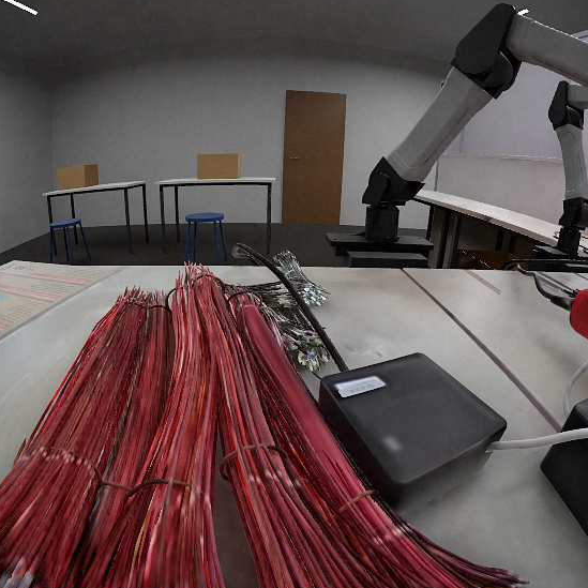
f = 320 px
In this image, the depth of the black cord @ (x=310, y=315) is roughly 235 millimetres.
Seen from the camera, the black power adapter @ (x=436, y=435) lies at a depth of 125 millimetres.
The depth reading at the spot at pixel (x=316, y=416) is 147 millimetres.
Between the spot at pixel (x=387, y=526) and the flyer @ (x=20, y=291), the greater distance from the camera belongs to the flyer @ (x=20, y=291).
